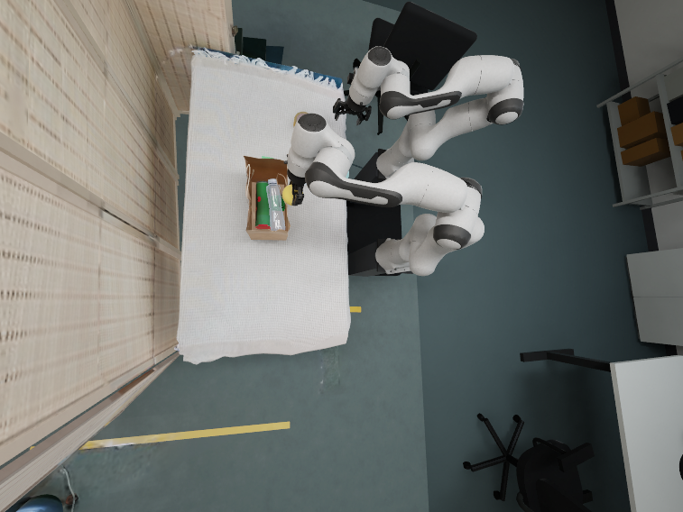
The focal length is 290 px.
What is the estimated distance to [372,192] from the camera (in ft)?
2.37

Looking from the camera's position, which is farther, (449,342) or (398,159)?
(449,342)

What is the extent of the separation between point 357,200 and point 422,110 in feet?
1.48

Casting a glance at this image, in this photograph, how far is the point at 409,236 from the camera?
47.06 inches

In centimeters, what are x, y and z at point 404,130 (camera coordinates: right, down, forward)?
(28.5, -56.8, 129.0)

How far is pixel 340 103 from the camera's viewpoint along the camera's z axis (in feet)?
3.53

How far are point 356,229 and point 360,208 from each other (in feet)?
0.53

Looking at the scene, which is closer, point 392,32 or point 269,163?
point 269,163

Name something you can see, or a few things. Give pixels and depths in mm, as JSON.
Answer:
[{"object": "green can", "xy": [261, 194], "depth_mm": 1271}]

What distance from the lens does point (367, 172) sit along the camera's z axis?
1.66 metres

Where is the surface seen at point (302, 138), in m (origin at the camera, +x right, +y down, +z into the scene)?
(-0.099, -0.300, 0.727)

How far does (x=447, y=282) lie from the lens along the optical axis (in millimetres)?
2419

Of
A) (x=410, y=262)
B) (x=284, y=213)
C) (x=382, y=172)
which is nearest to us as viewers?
(x=410, y=262)

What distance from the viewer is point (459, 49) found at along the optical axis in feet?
5.26

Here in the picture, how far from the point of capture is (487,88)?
0.92 meters

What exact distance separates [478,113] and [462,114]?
5.7 cm

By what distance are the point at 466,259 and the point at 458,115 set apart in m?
1.64

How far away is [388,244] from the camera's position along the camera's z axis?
139.8 centimetres
